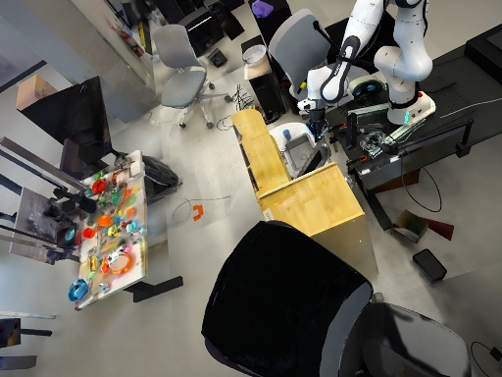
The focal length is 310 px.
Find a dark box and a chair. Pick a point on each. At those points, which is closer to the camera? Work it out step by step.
Dark box: pixel (429, 262), depth ≈ 184.7 cm
Chair: pixel (186, 88), depth ≈ 309.7 cm
Comparison: 184.7 < 309.7
Closer to the camera: dark box
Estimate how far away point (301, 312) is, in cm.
105.4
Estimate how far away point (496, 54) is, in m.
1.541
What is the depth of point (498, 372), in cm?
158.0
